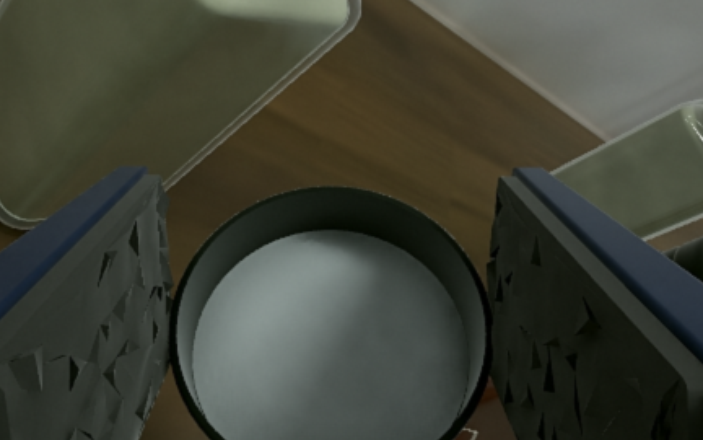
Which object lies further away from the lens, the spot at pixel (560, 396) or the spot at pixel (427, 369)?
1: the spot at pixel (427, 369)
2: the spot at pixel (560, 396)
1
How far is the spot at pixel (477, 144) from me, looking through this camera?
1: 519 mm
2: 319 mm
2
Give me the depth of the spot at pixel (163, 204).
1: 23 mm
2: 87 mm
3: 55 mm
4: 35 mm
2
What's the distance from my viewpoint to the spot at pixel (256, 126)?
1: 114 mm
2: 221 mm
2
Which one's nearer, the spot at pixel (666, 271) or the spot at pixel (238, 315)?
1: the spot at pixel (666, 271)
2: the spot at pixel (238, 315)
1
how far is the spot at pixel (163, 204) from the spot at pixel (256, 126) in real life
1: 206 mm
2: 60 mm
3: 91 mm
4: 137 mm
4
